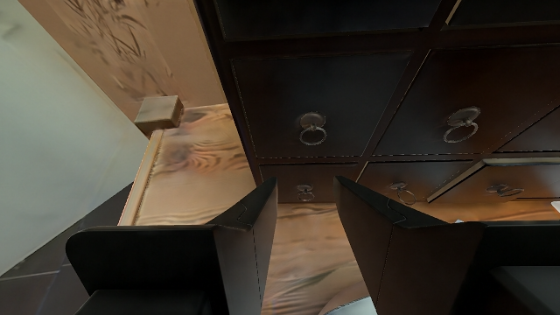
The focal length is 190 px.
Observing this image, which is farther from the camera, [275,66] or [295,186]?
[295,186]

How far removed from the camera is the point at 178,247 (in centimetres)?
3.5

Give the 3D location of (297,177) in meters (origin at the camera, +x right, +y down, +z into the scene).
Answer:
(0.018, 0.019, 0.193)

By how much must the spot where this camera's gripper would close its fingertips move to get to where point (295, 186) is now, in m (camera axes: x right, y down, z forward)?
(0.003, 0.016, 0.102)

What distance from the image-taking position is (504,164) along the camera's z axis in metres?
0.165

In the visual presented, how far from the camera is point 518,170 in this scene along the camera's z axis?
0.170 metres

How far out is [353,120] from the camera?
0.130 meters

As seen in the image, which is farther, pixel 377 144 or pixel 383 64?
pixel 377 144

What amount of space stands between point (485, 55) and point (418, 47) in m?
0.034

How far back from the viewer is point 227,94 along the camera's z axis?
0.379 feet

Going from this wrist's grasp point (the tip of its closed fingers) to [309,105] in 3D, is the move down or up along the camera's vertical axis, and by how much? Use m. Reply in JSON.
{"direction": "up", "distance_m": 0.048}

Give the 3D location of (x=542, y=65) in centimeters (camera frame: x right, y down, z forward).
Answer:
(13.2, -4.6, 9.8)

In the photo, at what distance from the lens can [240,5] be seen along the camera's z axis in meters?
0.078

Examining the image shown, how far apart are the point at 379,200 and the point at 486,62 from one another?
0.315 ft

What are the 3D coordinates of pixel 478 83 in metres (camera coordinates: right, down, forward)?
(0.109, -0.041, 0.107)

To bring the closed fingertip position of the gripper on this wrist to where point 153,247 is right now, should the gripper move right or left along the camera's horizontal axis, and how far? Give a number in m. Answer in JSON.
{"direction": "left", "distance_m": 0.037}

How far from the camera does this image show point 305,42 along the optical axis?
0.091 metres

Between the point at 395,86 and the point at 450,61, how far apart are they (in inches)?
0.98

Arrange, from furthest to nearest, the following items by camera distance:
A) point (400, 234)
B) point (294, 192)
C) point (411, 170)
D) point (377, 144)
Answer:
point (294, 192)
point (411, 170)
point (377, 144)
point (400, 234)

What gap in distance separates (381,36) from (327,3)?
0.030 m

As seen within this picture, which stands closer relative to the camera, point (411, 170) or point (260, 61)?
point (260, 61)

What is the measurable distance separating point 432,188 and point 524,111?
110mm

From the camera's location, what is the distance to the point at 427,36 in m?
0.088

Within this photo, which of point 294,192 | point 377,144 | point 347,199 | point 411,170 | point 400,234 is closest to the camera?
point 400,234

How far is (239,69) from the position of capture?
0.101m

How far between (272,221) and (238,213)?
0.027 meters

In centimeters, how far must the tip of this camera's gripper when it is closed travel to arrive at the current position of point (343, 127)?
5.5
